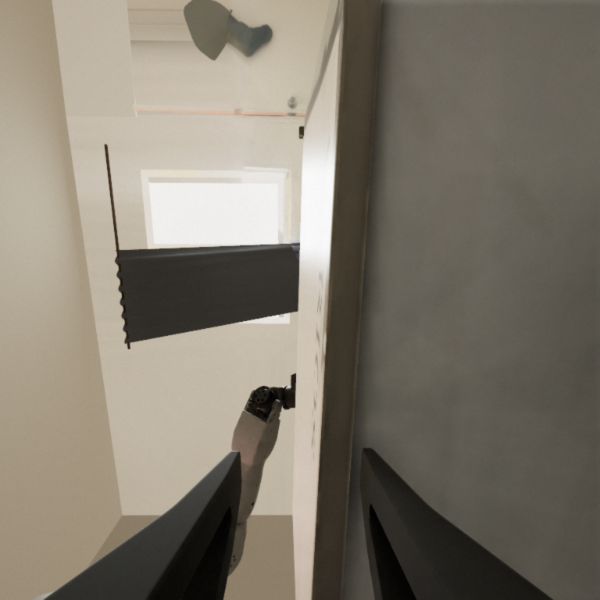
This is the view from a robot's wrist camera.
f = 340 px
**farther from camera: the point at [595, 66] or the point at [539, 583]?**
the point at [539, 583]

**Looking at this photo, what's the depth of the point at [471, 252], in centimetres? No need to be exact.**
12 cm

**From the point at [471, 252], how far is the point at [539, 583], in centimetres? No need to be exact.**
14 cm

